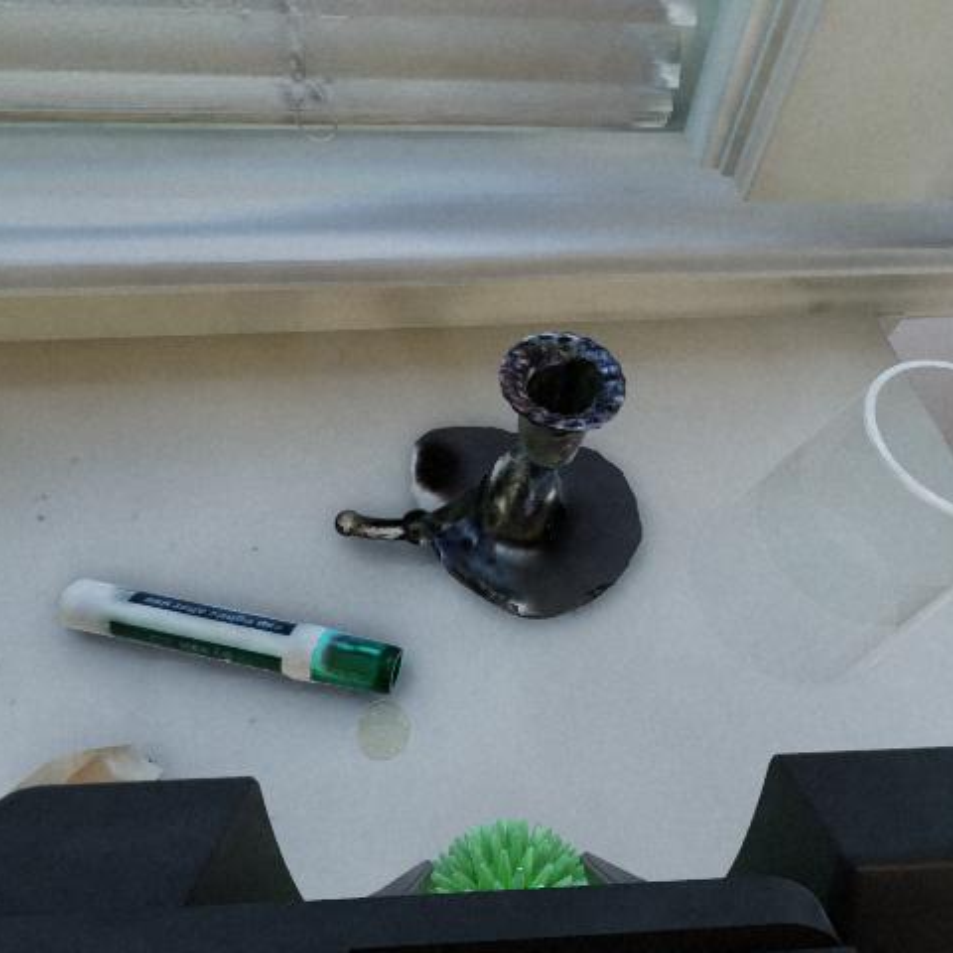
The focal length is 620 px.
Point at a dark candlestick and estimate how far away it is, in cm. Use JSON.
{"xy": [566, 501], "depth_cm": 25.8}
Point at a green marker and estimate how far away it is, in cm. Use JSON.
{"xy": [278, 656], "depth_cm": 21.2}
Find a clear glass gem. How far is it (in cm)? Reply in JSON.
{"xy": [392, 729], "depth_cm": 21.0}
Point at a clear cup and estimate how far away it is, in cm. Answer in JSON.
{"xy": [904, 550], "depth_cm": 17.1}
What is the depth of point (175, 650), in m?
0.22
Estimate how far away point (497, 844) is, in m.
0.12
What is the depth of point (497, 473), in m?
0.24
